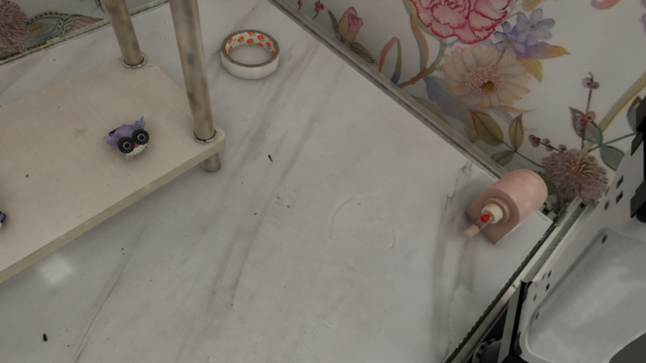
Between the spot at pixel (616,6) and the round white roll near (248,36), the one that lies farther from the camera is the round white roll near (248,36).
The distance from the camera to the spot at pixel (190,338) is 431 mm.
Of the spot at pixel (16,187) and the spot at pixel (523,165), the one nearer the lens is the spot at pixel (16,187).
